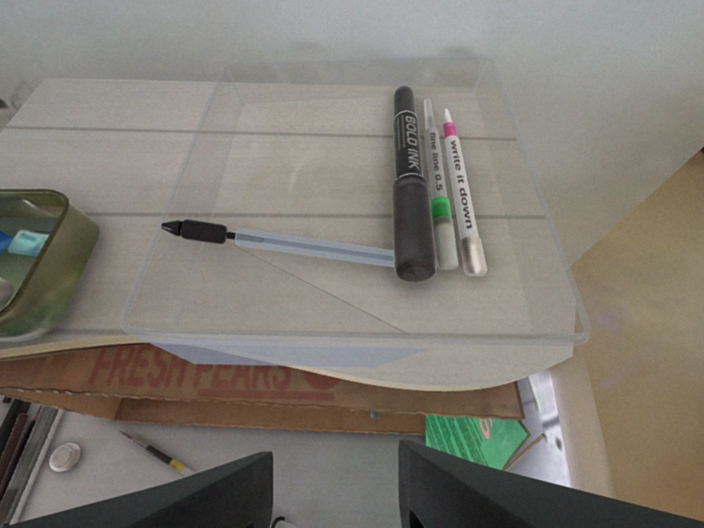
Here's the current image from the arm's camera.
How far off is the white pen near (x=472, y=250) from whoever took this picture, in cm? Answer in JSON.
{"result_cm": 16.3}
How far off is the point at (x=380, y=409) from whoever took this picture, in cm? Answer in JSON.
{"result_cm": 16.7}
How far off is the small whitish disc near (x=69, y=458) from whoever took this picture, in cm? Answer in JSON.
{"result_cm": 26.3}
